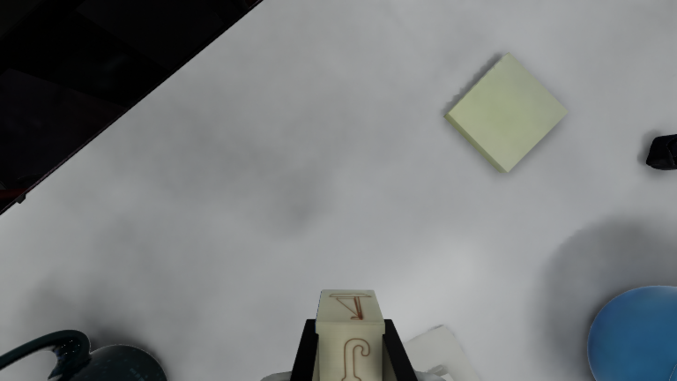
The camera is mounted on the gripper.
how far is the yellow sticky notes off the gripper centerline, left or right? [centimeters] Reply in plain English. Answer: The lateral offset of the yellow sticky notes from the gripper fingertips is 15.1 cm right.
In the eye-in-hand camera, how far vertically is the yellow sticky notes from the gripper's approach line? [centimeters] Reply in plain English. Answer: On the wrist cam picture, the yellow sticky notes is away from where the fingers aim, vertically, by 12.6 cm up.
How far is the yellow sticky notes from where the picture was taken? [centimeters] Reply in plain English. Answer: From the viewpoint of this photo, the yellow sticky notes is 18.5 cm away.
